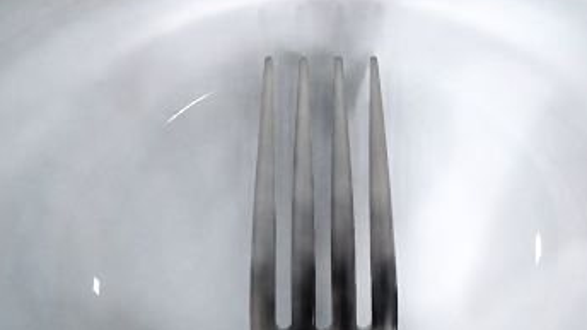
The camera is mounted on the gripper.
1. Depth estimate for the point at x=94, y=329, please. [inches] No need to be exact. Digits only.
7
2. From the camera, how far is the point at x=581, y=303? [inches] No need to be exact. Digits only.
6
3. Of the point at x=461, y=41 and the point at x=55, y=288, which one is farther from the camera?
point at x=55, y=288
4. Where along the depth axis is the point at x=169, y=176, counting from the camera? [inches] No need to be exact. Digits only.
6
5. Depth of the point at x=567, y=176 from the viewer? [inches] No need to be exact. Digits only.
6
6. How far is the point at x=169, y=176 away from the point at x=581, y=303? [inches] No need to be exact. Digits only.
3
